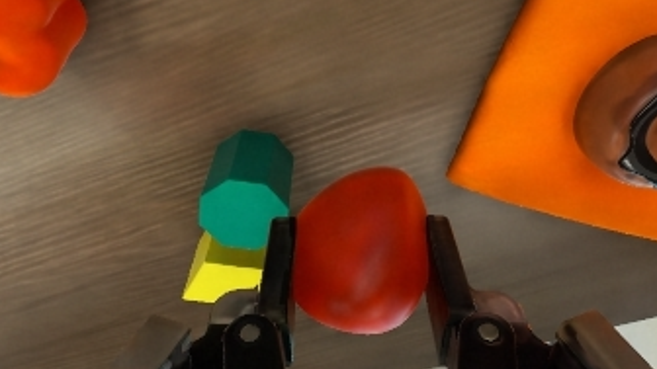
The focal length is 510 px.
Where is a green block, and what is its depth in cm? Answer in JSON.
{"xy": [241, 209], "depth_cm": 21.0}
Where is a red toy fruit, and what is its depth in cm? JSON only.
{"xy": [366, 207], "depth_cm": 13.3}
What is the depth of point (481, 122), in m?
0.225
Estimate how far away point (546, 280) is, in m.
0.296
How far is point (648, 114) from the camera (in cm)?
18.3
